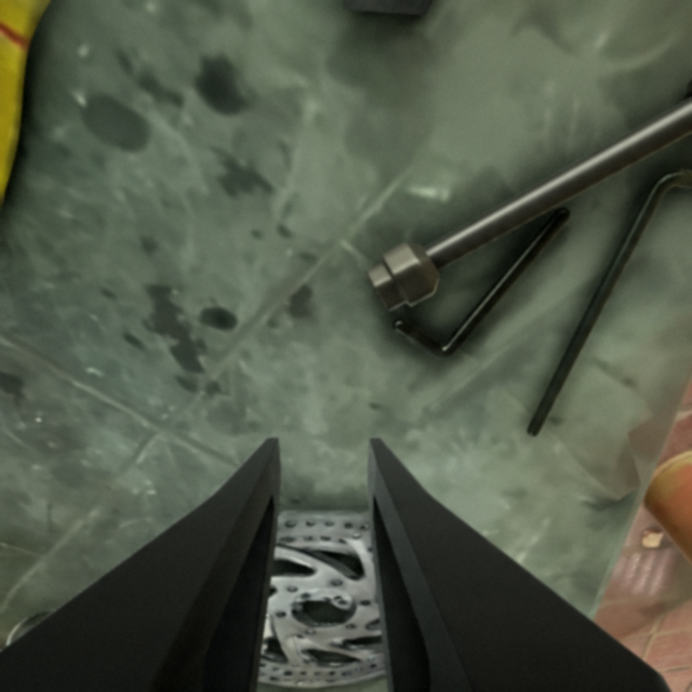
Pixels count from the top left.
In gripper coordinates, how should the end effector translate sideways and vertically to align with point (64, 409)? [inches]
Left: 4.3 in and down: 1.0 in.

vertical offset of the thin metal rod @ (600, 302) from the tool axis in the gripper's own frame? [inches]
Up: 0.8 in.

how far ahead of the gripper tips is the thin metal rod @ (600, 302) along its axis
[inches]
2.1 in.

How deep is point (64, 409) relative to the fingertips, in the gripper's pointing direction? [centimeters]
6.0 cm.

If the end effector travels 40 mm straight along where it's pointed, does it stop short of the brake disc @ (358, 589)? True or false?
True.

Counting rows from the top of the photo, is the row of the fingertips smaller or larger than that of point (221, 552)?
Smaller.

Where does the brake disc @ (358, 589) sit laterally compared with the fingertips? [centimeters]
Right: 1.4 cm.

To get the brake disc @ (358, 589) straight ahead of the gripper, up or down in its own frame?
Down.

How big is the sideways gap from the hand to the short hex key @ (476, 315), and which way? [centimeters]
Right: 5.5 cm.

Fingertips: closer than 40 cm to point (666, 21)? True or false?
True.

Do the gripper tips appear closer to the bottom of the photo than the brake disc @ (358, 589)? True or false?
False.

